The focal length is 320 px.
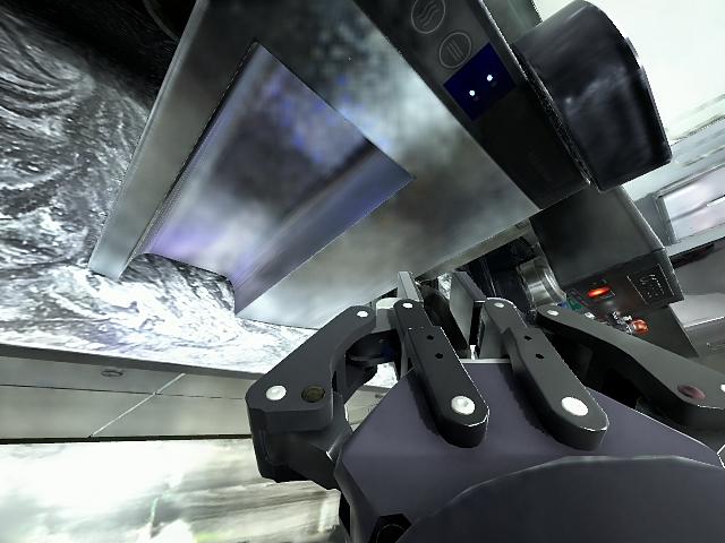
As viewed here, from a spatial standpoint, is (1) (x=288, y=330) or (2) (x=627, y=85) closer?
(2) (x=627, y=85)

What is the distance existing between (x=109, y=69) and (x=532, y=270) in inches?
43.15

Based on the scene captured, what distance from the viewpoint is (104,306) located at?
34.2 cm

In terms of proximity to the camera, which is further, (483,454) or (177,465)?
(177,465)

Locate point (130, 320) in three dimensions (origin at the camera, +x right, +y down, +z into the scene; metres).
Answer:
(-0.257, 0.055, 0.353)

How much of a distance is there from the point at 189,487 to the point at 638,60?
1.30 meters

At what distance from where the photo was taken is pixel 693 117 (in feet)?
1.61

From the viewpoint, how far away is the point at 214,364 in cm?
39.5

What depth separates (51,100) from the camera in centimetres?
39.6

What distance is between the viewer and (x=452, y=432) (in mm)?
70

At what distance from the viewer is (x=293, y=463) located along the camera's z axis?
0.273 feet

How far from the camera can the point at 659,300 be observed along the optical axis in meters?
0.47

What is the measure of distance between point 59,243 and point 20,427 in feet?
1.98

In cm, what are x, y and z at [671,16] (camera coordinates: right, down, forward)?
(36.0, -29.8, 37.1)

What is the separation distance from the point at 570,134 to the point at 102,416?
86.5cm

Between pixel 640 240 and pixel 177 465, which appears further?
pixel 177 465

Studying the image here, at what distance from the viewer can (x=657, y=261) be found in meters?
0.37
